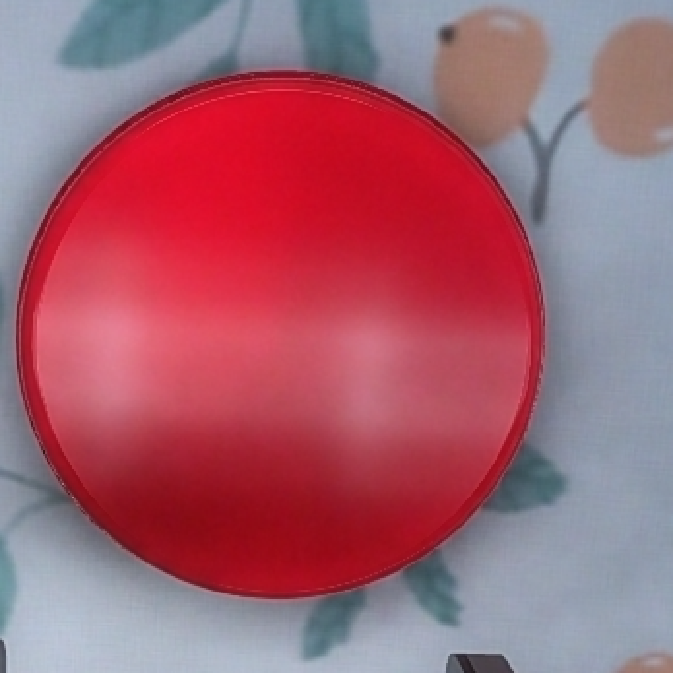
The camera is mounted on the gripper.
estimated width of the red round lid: 9.3 centimeters
